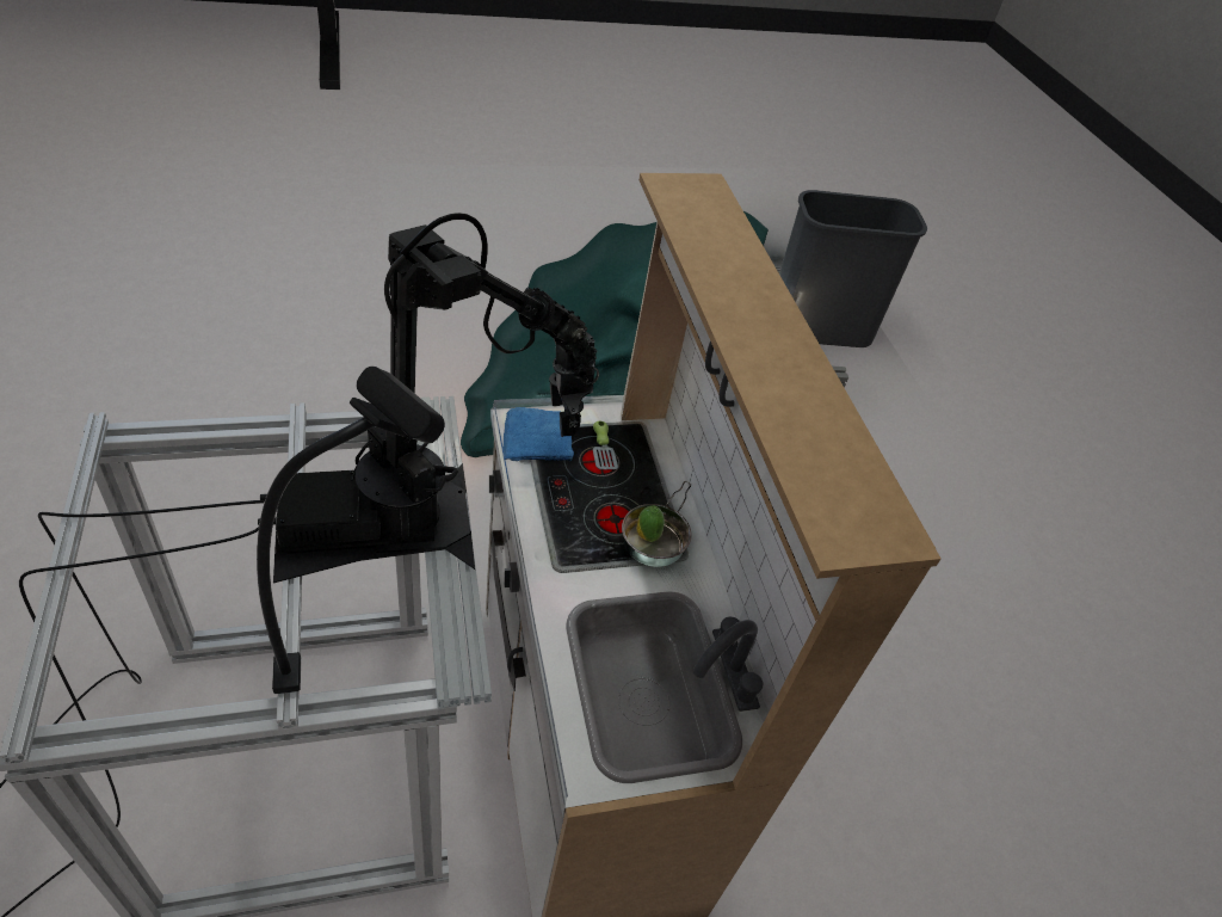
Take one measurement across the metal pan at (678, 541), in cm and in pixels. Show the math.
Actual size ≈ 9.4 cm
Edge pixels: (622, 524), (688, 524)
Size in pixels = 688 − 622 = 66 px
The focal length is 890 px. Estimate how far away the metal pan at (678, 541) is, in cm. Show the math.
Distance from the camera = focal length × actual size ÷ size in pixels = 890 × 9.4 ÷ 66 = 126.8 cm
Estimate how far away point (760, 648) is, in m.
1.099
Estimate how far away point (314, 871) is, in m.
1.349
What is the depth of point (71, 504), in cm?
110.1
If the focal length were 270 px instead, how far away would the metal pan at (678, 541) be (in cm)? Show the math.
Distance from the camera = focal length × actual size ÷ size in pixels = 270 × 9.4 ÷ 66 = 38.5 cm
